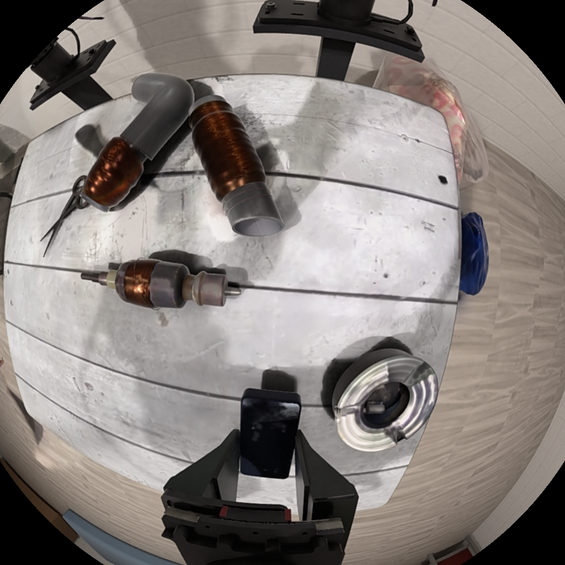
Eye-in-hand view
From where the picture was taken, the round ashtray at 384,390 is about 16 cm away.
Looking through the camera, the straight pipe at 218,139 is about 12 cm away.
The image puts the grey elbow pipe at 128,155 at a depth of 13 cm.
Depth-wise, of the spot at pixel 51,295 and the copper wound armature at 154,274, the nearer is the copper wound armature at 154,274.
